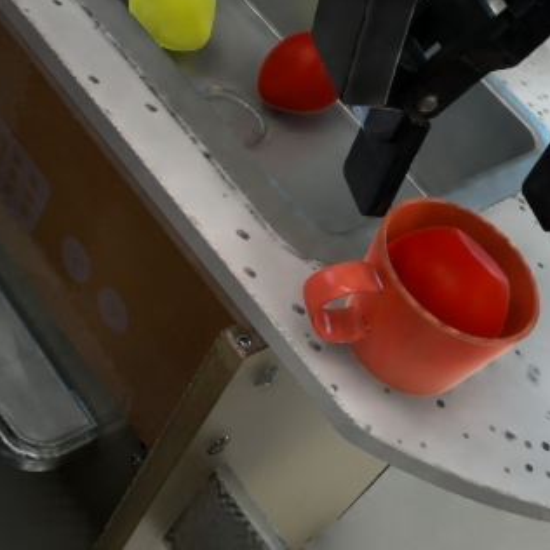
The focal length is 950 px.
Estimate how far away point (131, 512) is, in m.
0.372
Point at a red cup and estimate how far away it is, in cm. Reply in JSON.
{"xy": [376, 298], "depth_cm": 28.8}
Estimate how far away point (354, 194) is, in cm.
27.2
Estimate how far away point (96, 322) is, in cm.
36.4
